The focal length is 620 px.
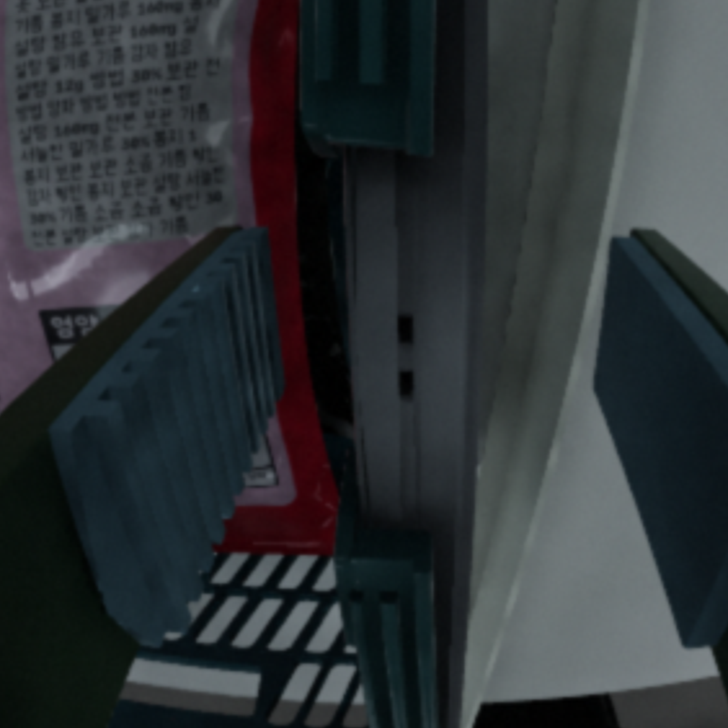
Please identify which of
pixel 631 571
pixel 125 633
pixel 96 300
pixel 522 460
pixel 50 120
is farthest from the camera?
pixel 631 571

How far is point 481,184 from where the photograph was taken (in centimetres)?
6.3

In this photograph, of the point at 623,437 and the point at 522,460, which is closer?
the point at 623,437

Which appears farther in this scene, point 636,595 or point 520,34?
point 636,595

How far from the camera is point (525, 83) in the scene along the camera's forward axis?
19.6 centimetres

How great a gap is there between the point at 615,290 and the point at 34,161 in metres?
0.117

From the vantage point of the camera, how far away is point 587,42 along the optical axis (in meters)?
0.184

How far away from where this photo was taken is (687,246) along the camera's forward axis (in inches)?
8.72

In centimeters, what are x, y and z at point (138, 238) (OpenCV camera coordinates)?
(-4.9, -2.7, 12.8)

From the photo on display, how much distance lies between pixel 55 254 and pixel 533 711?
768 mm

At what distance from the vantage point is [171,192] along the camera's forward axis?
12.5 cm

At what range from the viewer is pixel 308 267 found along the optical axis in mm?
188

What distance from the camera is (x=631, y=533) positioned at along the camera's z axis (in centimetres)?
29.5

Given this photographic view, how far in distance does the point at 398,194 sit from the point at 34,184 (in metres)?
0.095

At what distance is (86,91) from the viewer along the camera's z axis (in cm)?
11.2

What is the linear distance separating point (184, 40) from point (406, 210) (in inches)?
3.08

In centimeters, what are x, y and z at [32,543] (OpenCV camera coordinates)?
(-2.2, 1.2, 3.6)

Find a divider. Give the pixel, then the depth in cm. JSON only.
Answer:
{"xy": [517, 496], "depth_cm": 25.1}
